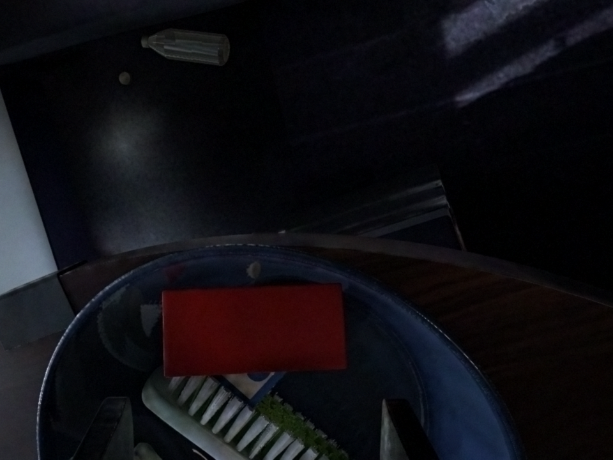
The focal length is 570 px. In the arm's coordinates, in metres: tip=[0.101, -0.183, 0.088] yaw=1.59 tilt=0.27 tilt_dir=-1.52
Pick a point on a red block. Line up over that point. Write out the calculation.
Red block: at (204, 337)
Where the gripper would land: (277, 371)
Error right in the picture ~ -0.024 m
Error up in the picture ~ 0.012 m
Picture right, in the arm's axes = (cos(yaw), sin(yaw)) = (cos(1.59), sin(1.59)) = (-0.019, 1.000)
Picture up, in the arm's axes = (-sin(yaw), cos(yaw)) = (-1.000, -0.019)
Move = error right * picture right + error up * picture up = -0.024 * (-0.019, 1.000) + 0.012 * (-1.000, -0.019) = (-0.012, -0.024) m
New position = tip + move = (0.101, -0.183) + (-0.012, -0.024) = (0.089, -0.207) m
Length of the move = sqrt((-0.012)**2 + (-0.024)**2) = 0.027 m
Lined up before the move (within 0.02 m)? 0.027 >= 0.02, so no
